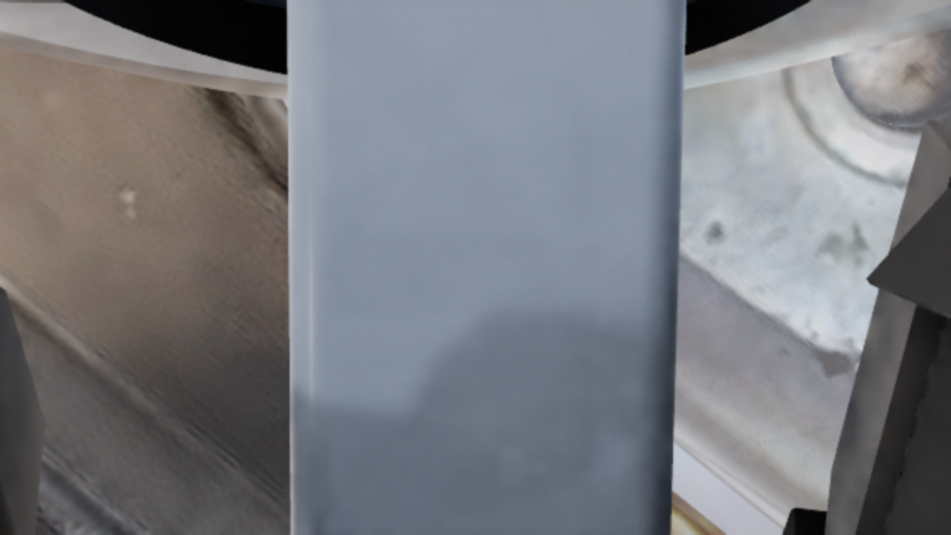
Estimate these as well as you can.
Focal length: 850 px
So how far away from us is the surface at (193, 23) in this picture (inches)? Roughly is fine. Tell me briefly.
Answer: Its depth is about 3 inches.
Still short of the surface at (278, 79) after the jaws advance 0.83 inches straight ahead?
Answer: yep
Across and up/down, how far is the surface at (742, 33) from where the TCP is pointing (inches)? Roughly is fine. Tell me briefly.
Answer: Slide 1 inch right and 1 inch up.
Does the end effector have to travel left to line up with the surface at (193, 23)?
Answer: yep
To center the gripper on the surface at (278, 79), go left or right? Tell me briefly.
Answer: Left, judging by the image.
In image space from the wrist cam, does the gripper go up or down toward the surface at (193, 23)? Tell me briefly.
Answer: Needs to go up.
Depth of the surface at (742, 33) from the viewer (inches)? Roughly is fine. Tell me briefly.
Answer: The depth is 3 inches.
